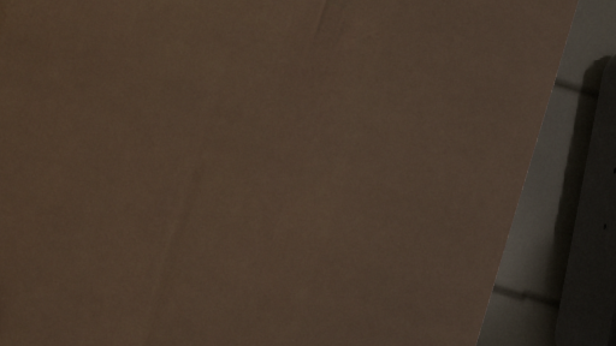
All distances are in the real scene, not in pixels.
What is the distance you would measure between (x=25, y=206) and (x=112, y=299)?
1.22 inches

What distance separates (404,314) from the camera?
18.7cm

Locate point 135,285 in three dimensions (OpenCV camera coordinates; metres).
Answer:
(-0.041, 0.027, 0.185)

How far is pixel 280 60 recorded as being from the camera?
19.0 centimetres

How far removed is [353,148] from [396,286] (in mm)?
35

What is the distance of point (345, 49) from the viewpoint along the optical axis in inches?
7.51

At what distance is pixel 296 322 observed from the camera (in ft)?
0.61

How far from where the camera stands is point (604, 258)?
1087 millimetres

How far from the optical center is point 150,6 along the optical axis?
19.0 centimetres

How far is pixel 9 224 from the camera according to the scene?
185 mm

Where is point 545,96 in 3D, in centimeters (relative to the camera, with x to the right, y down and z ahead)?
(5.7, -1.8, 19.2)

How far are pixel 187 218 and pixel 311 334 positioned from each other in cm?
4.1

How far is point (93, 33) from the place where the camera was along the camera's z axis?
0.619 ft

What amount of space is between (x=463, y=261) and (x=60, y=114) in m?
0.10

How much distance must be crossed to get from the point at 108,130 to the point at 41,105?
18mm

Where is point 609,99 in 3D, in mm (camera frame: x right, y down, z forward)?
(447, -110, 1188)

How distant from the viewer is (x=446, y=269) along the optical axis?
0.618ft

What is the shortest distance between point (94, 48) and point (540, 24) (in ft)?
0.36
